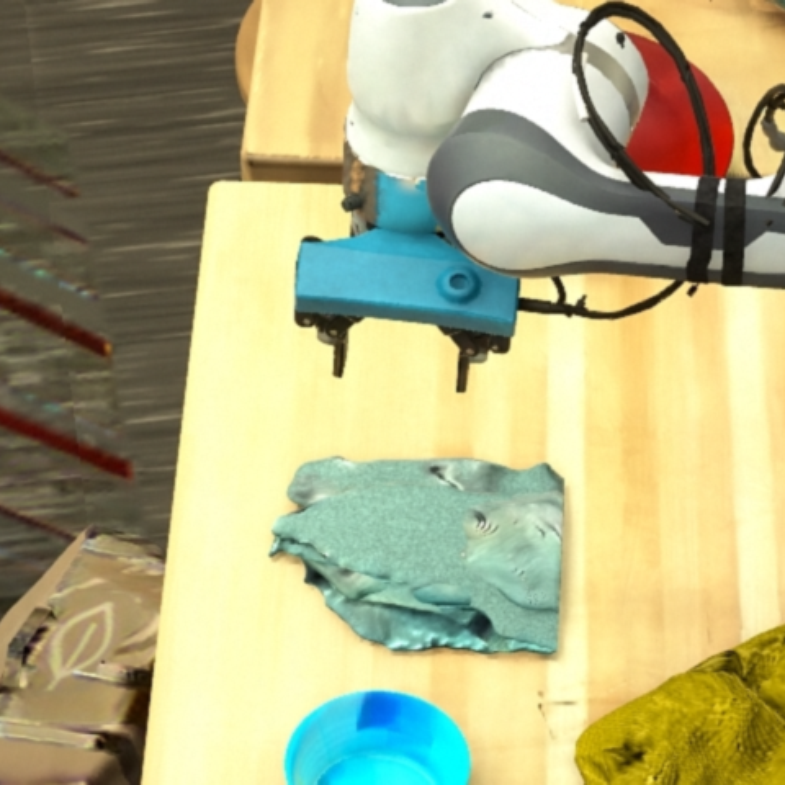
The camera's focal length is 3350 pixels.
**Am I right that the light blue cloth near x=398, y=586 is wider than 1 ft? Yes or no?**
no

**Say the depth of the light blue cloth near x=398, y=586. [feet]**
7.5 ft

